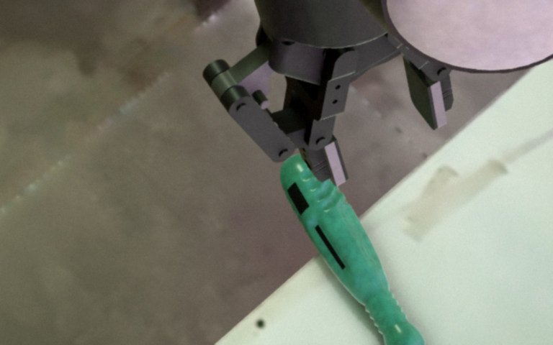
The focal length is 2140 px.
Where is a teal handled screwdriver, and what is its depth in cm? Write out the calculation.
Location: (359, 259)
Edges: (329, 267), (371, 242)
Size in the image = √((371 - 329)² + (267 - 242)²) = 49 px
Actual size ≈ 2.5 cm
Distance from the camera = focal length × actual size / size in the image = 2140 × 2.5 / 49 = 109.2 cm
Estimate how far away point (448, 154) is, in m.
1.13
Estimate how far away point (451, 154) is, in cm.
113.0
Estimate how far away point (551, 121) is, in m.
1.13
